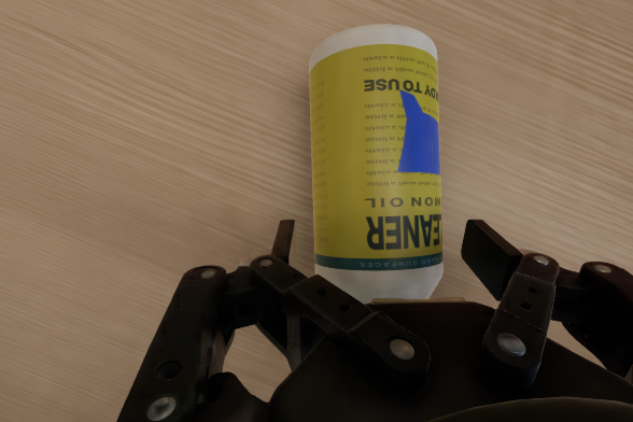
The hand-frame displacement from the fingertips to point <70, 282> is 197 mm left, 52 mm down and 32 mm forward.
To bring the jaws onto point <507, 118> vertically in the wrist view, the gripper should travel 48 mm up.
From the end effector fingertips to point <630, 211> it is 180 mm.
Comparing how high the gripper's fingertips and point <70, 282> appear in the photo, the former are higher.
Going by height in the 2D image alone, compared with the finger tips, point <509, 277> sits lower.
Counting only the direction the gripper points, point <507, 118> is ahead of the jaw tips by 61 mm.
